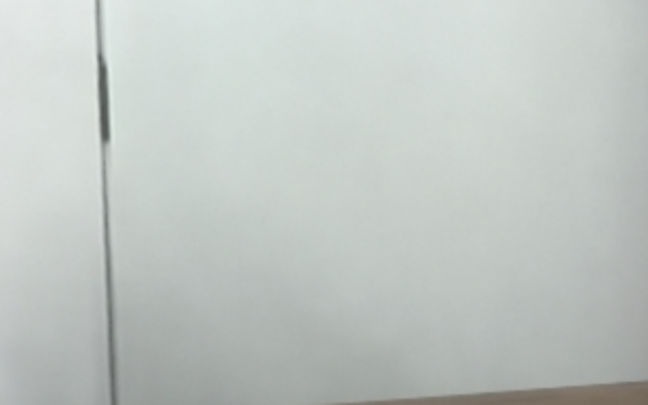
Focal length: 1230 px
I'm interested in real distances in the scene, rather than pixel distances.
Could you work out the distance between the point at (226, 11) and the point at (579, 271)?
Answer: 10.8 inches
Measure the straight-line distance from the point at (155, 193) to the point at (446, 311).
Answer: 7.7 inches
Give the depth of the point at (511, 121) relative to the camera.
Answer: 29.8 inches
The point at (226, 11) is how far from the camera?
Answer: 27.7 inches
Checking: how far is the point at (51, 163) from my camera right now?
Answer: 27.4 inches
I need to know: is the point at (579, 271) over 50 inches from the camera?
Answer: no
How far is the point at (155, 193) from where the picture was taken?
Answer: 27.9 inches
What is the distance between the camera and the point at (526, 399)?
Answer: 26.8 inches
